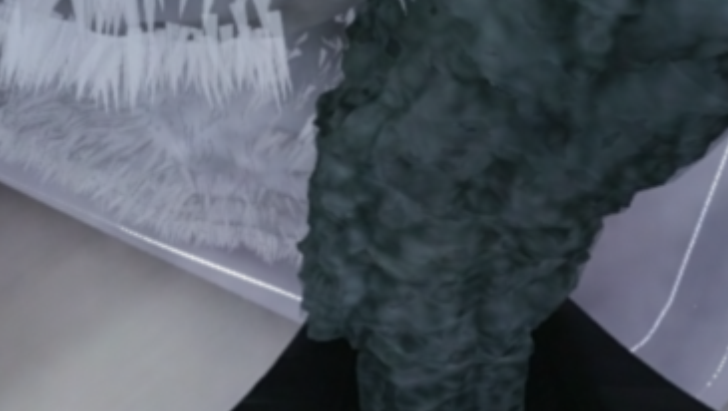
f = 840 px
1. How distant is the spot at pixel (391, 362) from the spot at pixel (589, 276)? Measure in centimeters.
approximately 9.7cm
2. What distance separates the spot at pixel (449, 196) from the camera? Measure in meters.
approximately 0.083m
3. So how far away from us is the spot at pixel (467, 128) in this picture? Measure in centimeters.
approximately 7.7cm
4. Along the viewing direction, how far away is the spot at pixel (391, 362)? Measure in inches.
approximately 4.0in
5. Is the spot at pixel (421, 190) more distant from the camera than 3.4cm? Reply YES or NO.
YES
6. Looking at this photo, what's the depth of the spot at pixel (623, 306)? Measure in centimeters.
approximately 18.6cm
